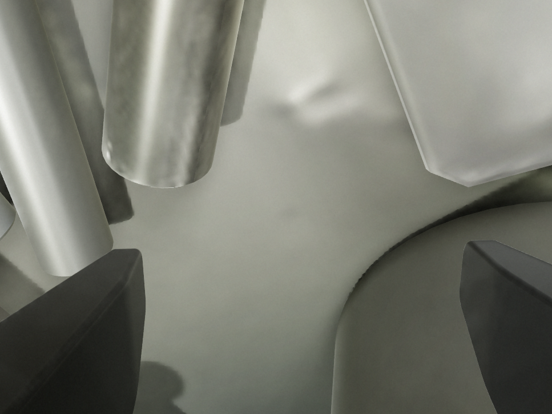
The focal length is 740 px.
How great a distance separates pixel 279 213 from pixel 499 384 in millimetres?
161

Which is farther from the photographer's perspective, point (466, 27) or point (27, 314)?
point (466, 27)

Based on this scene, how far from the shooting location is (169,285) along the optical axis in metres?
0.284

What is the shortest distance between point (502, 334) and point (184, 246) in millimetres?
185

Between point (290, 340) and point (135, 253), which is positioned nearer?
point (135, 253)

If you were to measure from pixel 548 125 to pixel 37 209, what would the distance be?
0.151m

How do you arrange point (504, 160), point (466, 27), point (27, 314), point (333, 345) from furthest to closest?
point (333, 345), point (504, 160), point (466, 27), point (27, 314)

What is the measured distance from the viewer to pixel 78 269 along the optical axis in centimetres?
24.7

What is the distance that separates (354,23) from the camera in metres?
0.209

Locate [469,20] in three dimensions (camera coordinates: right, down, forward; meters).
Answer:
(0.044, -0.043, 0.169)

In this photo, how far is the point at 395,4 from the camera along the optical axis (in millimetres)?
168

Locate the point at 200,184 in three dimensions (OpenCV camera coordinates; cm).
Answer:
(-2.6, -0.8, 25.1)

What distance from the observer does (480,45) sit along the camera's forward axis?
0.566 ft

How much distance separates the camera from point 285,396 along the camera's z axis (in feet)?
1.047

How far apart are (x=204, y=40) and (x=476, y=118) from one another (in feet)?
0.231

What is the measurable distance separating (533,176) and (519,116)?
0.187ft

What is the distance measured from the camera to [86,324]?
0.078 metres

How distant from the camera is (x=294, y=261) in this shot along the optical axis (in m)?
0.269

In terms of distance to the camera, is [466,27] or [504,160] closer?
[466,27]

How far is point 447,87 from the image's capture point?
180 mm

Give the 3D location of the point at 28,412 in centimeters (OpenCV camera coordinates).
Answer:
(-2.1, 1.8, 6.3)

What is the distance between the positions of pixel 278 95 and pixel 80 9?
64mm

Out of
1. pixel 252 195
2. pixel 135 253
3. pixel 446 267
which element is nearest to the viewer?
pixel 135 253
